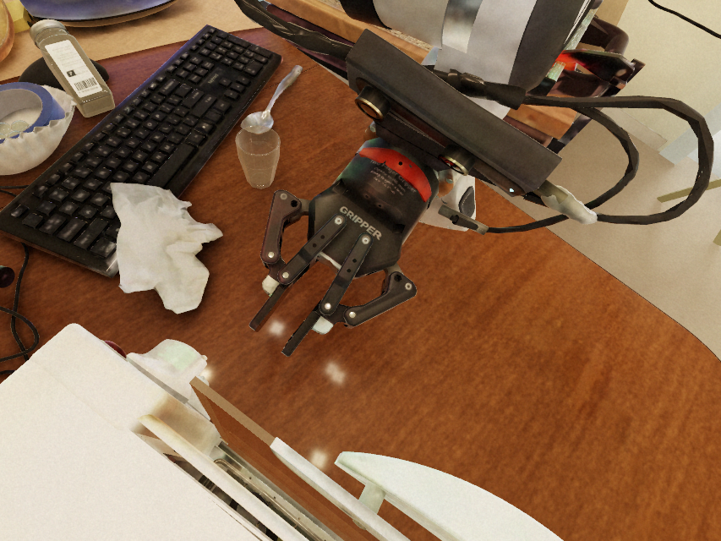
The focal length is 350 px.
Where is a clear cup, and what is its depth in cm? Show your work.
Pixel: (259, 144)
Edges: (255, 125), (266, 187)
Span in the image = √((266 - 255)² + (187 - 125)²) = 63 px
Physical span ≈ 7.4 cm
Distance = focal length × physical span / span in the image = 350 × 7.4 / 63 = 41.1 cm
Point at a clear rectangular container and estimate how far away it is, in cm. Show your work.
Pixel: (87, 89)
Edges: (59, 82), (90, 60)
Span in the image = √((90 - 59)² + (82 - 60)²) = 38 px
Physical span ≈ 4.9 cm
Distance = focal length × physical span / span in the image = 350 × 4.9 / 38 = 45.1 cm
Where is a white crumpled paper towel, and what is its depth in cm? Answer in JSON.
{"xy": [153, 240], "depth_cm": 35.8}
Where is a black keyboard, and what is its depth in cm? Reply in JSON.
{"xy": [166, 157], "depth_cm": 43.7}
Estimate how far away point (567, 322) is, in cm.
40.1
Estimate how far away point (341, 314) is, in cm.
25.8
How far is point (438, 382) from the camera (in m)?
0.350
